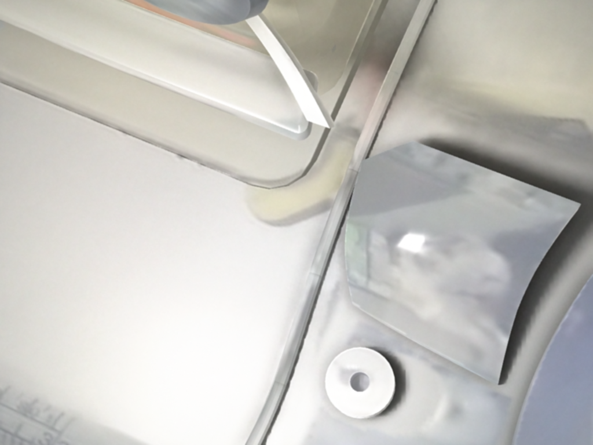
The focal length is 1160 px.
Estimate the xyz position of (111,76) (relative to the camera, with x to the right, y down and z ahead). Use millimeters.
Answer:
(-63, -49, 392)

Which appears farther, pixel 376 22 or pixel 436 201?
pixel 376 22

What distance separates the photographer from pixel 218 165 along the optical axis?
381mm

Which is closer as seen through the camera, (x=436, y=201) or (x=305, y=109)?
(x=305, y=109)

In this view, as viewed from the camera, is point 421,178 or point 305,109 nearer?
point 305,109

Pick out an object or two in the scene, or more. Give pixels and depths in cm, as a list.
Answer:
- bobbin [366,394]: 35.0 cm

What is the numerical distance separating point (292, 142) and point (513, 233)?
8.0cm

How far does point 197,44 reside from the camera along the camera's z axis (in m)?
0.32

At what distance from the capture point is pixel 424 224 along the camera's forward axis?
35.0 cm

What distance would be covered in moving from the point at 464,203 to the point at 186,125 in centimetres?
9.8

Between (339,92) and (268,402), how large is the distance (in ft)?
0.34

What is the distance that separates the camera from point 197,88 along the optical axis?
31.2 cm

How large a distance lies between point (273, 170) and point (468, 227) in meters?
0.07

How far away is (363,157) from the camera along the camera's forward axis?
37.2cm

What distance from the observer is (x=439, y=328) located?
1.159 ft

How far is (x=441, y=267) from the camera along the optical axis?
34.9 centimetres

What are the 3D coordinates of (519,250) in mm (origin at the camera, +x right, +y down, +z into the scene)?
(66, 8, 344)

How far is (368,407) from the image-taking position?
1.146ft
